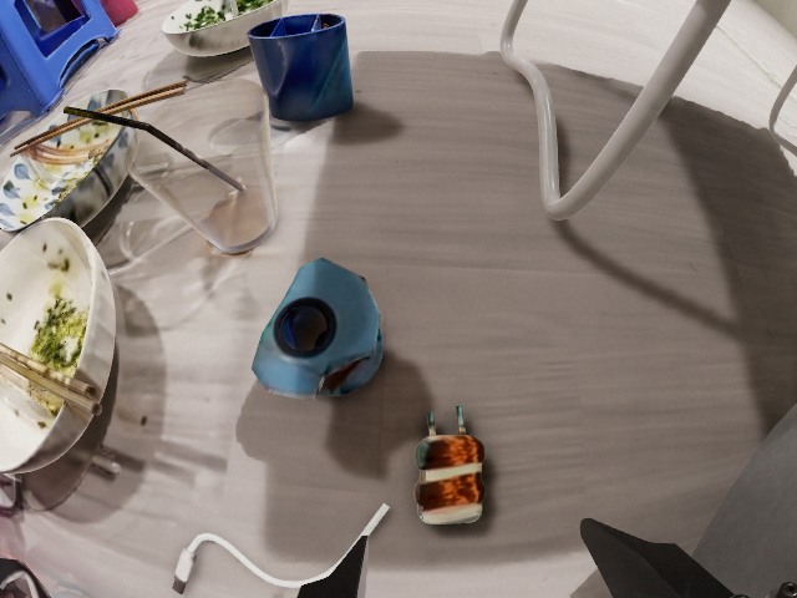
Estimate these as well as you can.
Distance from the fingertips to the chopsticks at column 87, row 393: one hundred ninety-eight millimetres.
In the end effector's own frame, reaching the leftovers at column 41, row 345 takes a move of three hundred twenty-nine millimetres to the left, thirty-four millimetres up and one hundred twenty-two millimetres forward.
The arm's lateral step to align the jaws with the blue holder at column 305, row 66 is one hundred four millimetres to the left.
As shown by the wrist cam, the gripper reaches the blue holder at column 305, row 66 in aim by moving up.
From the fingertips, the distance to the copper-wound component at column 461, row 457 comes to ninety-two millimetres.
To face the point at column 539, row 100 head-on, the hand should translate one hundred one millimetres to the right and two hundred fifty-two millimetres up.
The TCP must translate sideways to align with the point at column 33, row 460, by two hundred forty-six millimetres to the left.
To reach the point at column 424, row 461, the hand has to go left.
